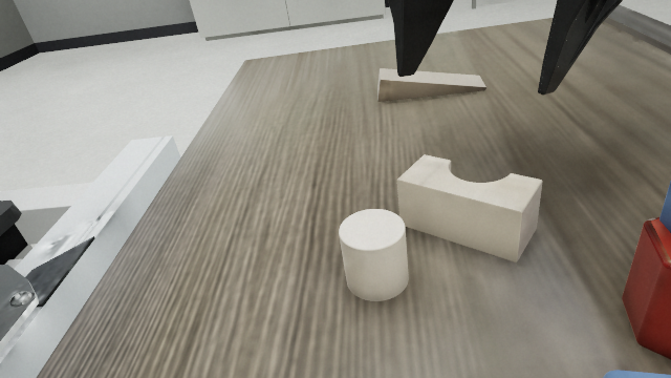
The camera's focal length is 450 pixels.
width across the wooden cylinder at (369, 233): 1.1 inches
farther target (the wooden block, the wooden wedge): the wooden wedge
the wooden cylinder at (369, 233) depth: 7.5 inches
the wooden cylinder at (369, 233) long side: 1.6 inches
